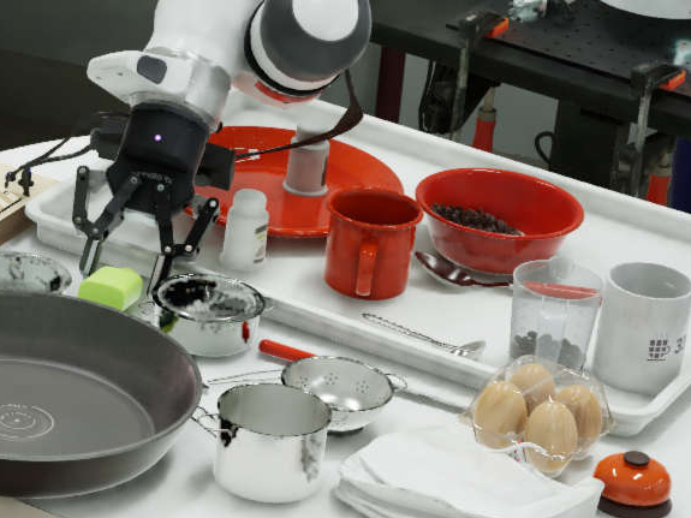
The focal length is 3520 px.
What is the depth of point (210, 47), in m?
3.237
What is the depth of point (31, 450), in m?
2.934
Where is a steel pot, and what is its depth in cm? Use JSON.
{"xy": [270, 421], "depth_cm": 297.3}
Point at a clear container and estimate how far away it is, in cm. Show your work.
Pixel: (564, 321)
Edges: (512, 306), (595, 316)
Size in pixels = √((595 - 512)² + (316 - 306)²) = 84 px
True size ≈ 7.5 cm
Distance from the camera = focal length · true size / size in pixels = 3520 · 7.5 / 84 = 314.3 cm
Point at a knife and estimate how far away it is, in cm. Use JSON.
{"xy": [266, 344], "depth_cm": 314.3}
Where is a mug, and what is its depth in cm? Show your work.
Pixel: (627, 322)
Edges: (632, 392), (654, 262)
Size in pixels = √((654 - 632)² + (392 - 262)²) = 132 px
True size ≈ 12.4 cm
Distance from the camera = focal length · true size / size in pixels = 3520 · 12.4 / 132 = 330.7 cm
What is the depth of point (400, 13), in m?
3.743
